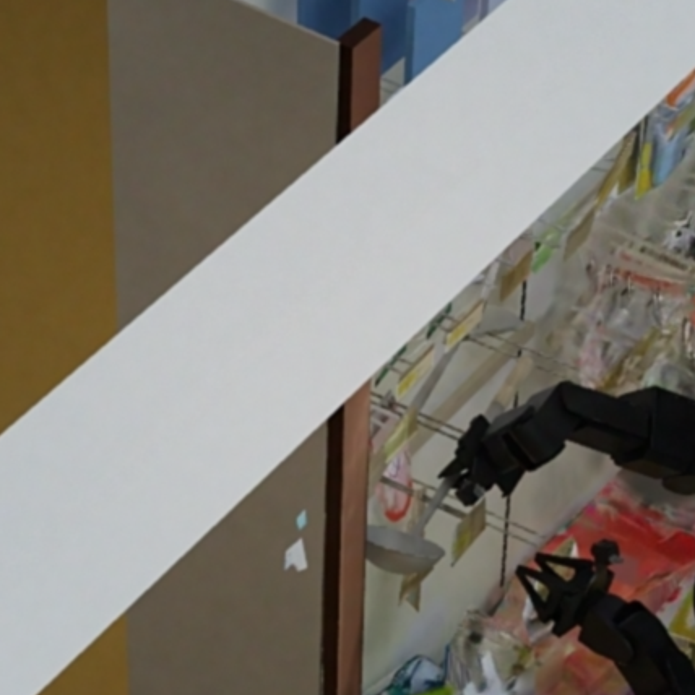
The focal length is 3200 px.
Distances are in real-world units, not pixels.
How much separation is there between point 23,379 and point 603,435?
204.8cm

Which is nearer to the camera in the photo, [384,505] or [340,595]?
[340,595]

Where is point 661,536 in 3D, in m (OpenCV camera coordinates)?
(0.546, 0.329, 5.550)

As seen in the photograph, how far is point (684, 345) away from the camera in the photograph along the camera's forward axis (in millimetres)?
4961

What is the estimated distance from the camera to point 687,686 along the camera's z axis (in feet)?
13.257

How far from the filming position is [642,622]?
4072 mm

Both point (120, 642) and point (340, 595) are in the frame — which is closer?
point (340, 595)

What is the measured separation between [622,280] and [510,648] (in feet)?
2.318

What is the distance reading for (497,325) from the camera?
4616 millimetres

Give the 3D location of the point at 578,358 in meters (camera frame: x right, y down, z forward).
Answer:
(0.341, 0.016, 4.702)

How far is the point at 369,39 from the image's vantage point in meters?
3.556

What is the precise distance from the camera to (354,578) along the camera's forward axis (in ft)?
13.475

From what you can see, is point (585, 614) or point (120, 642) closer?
point (585, 614)

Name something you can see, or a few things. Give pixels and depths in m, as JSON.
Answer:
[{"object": "grey ladle", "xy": [392, 556], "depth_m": 4.127}]

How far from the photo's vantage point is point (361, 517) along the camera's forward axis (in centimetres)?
404.8

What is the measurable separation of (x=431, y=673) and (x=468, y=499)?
3.474 ft

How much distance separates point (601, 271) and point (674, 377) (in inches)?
10.98

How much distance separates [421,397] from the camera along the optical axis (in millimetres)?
4486
